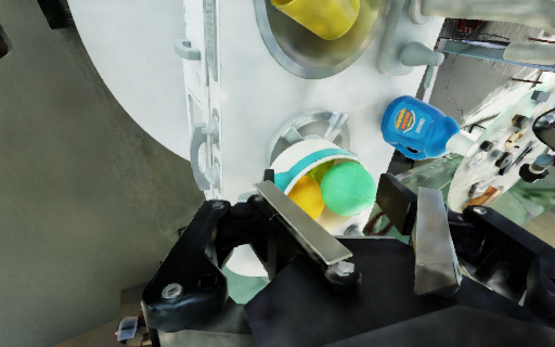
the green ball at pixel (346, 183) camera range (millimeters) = 265
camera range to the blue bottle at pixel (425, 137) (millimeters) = 327
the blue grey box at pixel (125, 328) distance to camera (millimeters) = 1603
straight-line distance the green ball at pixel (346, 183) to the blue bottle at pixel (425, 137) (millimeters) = 146
